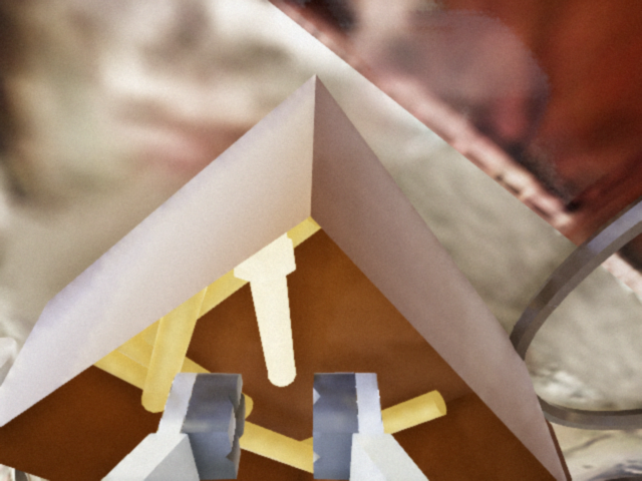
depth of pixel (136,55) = 93 millimetres
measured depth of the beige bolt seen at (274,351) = 122 millimetres
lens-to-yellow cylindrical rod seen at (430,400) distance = 151 millimetres
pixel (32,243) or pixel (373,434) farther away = pixel (32,243)
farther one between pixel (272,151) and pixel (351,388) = pixel (351,388)
